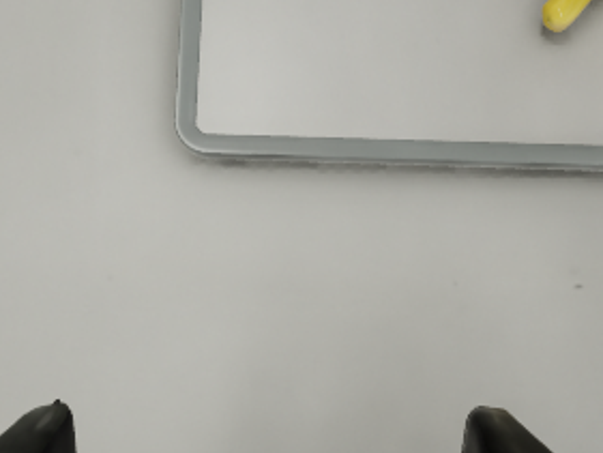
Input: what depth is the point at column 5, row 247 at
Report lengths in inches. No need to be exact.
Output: About 11 in.
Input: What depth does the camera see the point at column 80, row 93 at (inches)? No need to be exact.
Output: About 12 in.
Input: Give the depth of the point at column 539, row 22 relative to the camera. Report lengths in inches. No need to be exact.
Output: About 12 in.
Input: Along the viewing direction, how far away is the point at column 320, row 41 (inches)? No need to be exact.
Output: About 11 in.
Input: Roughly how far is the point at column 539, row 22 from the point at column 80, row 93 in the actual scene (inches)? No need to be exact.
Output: About 7 in.
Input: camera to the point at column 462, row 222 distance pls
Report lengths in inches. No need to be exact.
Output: About 12 in.
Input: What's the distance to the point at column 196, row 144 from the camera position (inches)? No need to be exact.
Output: About 11 in.
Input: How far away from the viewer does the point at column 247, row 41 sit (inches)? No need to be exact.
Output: About 11 in.
